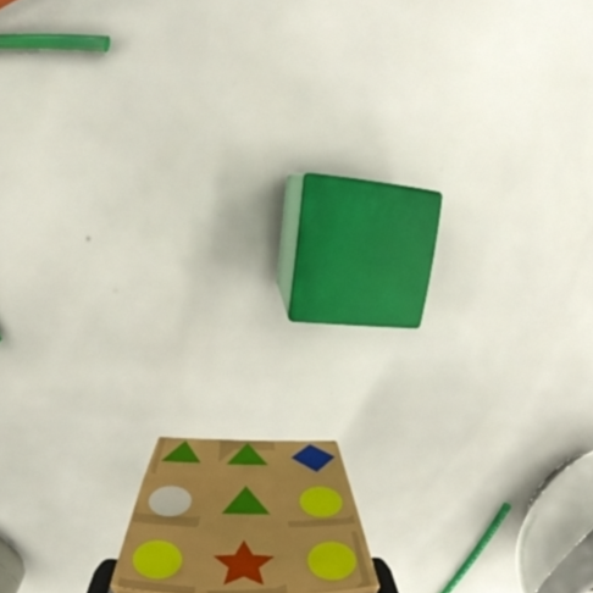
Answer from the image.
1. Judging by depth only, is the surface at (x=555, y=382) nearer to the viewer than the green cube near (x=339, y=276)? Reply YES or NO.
NO.
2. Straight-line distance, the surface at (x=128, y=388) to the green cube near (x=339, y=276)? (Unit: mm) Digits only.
125
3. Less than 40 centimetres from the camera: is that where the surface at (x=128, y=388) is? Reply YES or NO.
YES.
